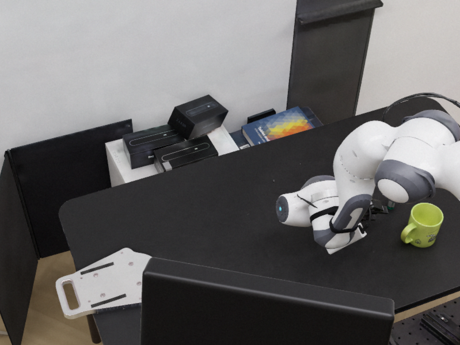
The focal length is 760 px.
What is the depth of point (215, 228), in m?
2.186
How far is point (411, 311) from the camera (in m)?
2.853
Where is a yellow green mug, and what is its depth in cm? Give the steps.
Position in the image: (422, 227)
Edge pixels: (414, 245), (430, 204)
Span in the image = √((430 - 414)² + (245 - 204)²) = 44 px
True span ≈ 12.5 cm
Distance = focal length · true span / span in the image = 760 · 12.5 / 44 = 215.9 cm
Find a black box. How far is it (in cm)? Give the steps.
Position in the image: (193, 114)
Edge pixels: (191, 100), (204, 133)
Span in the image = √((204 - 191)² + (133 - 100)²) = 35 px
True span ≈ 12.5 cm
Distance = focal length · true span / span in the image = 760 · 12.5 / 35 = 271.4 cm
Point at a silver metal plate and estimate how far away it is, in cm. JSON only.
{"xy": [120, 267], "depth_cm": 207.7}
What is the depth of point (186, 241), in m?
2.158
